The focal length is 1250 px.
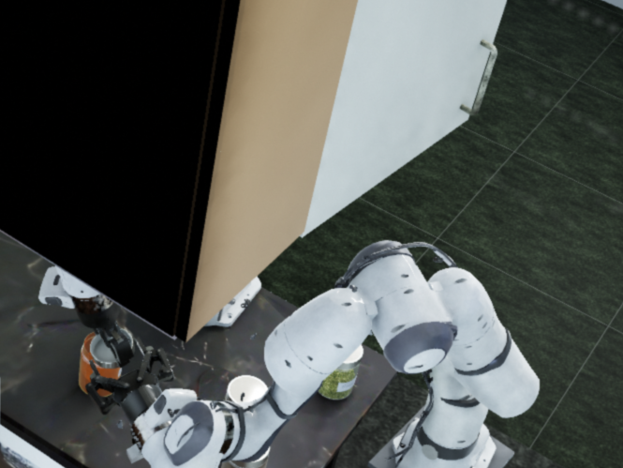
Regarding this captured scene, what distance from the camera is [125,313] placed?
8.527ft

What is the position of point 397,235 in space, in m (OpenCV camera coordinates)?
(0.275, 0.006, 4.005)

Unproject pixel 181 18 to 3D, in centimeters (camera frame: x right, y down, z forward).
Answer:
(-14.0, -23.2, 135.0)

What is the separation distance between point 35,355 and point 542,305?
73.82 inches

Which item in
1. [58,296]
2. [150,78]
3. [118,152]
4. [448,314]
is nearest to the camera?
[150,78]

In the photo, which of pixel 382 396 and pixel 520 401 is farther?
pixel 382 396

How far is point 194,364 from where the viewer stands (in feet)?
8.309

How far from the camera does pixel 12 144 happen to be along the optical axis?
1628mm

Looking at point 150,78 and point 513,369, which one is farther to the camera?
point 513,369

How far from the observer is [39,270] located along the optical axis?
2645 millimetres

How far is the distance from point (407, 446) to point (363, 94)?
0.887 m

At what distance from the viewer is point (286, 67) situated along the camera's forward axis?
4.895ft

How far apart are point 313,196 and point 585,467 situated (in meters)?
1.891

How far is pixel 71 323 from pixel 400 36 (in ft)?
3.647

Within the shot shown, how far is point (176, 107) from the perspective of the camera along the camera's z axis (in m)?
1.425

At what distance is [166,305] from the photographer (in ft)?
5.333

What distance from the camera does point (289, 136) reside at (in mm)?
1613
